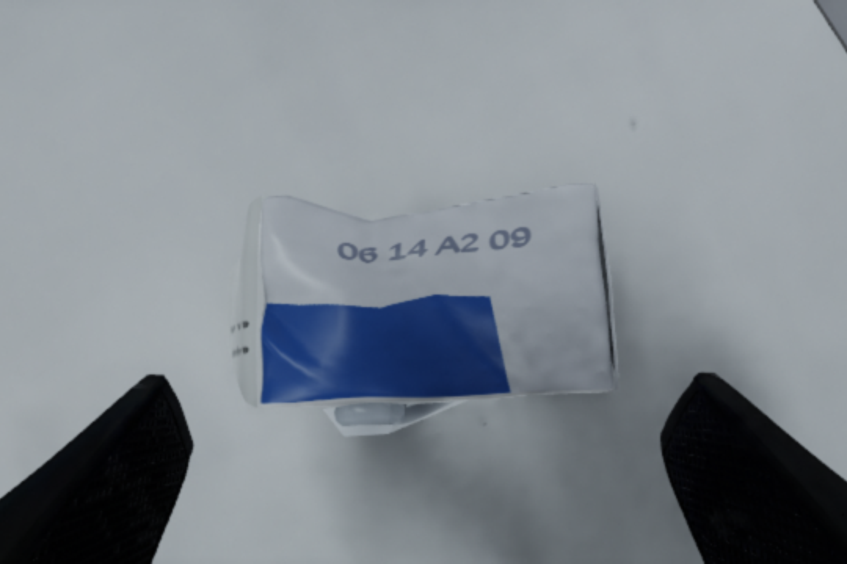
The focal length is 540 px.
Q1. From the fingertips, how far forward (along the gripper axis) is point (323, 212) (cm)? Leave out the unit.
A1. 1.0

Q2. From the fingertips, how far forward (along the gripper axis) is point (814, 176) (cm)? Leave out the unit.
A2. 11.9

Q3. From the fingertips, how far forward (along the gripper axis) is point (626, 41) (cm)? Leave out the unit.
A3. 15.4

